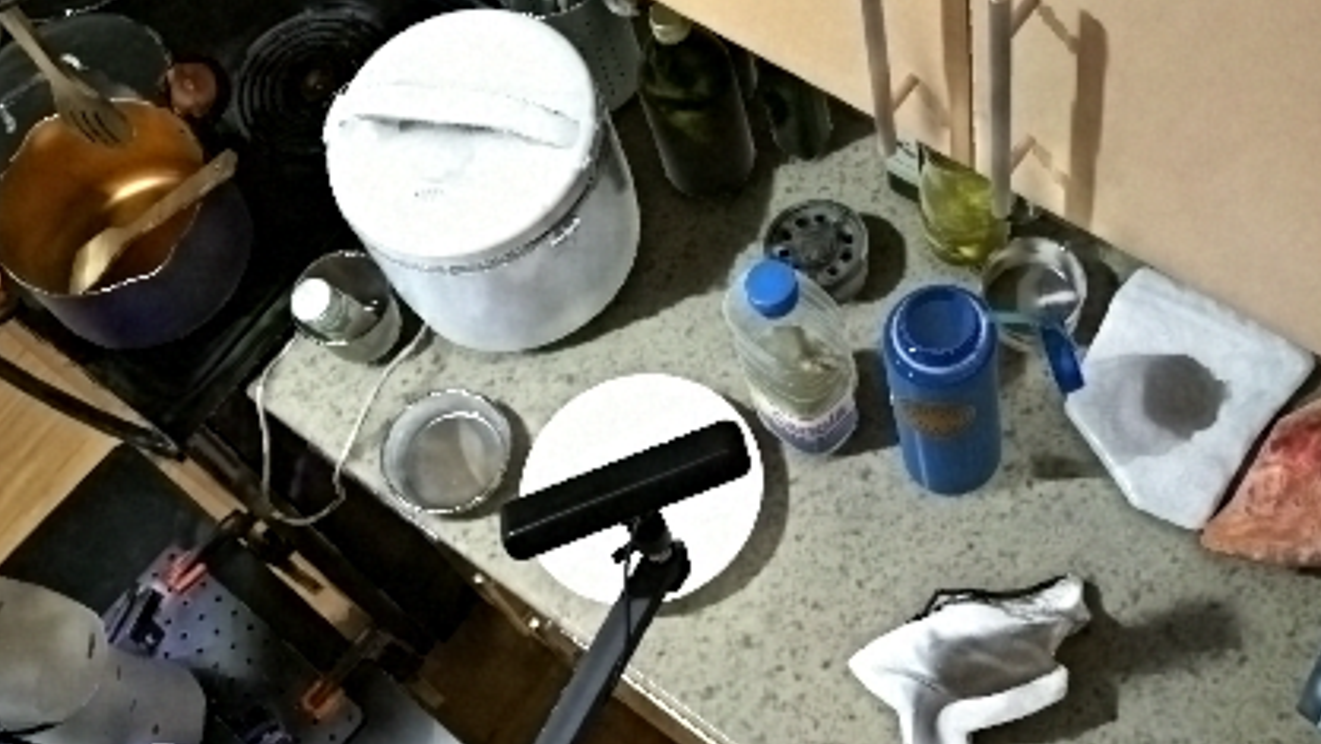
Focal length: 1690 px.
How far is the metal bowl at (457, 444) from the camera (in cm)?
165.1
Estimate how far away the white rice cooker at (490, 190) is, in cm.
161.1
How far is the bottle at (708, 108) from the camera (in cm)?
163.5
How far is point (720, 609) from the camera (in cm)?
156.0
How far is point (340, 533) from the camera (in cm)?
206.5
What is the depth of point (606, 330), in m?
1.70
